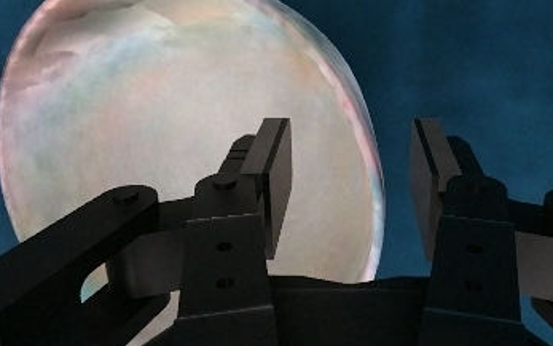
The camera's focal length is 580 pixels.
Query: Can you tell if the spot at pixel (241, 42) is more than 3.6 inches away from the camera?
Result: Yes
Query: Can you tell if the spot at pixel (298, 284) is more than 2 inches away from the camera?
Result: Yes
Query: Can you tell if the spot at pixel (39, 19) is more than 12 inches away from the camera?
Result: No
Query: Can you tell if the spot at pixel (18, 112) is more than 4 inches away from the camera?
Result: Yes
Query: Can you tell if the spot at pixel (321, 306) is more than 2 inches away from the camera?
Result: Yes
